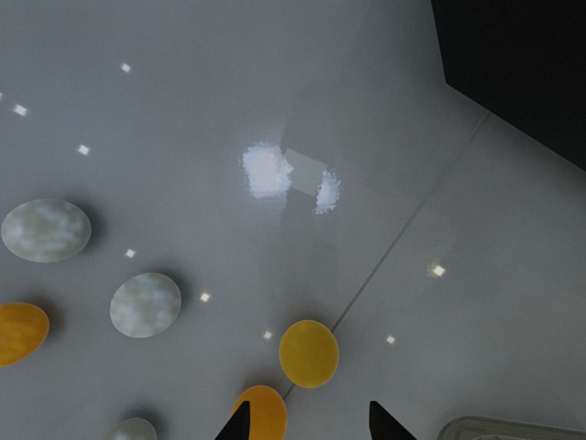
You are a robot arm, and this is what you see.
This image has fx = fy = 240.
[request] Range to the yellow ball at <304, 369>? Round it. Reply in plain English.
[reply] The camera sees the yellow ball at <304, 369> at a depth of 15 centimeters.
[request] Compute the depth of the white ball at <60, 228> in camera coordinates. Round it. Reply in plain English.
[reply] In this image, the depth of the white ball at <60, 228> is roughly 14 centimeters.
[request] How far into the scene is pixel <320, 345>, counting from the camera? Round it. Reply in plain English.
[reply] Looking through the camera, pixel <320, 345> is about 15 centimeters away.
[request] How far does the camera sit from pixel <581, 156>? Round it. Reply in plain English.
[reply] The z-distance from the camera to pixel <581, 156> is 13 centimeters.
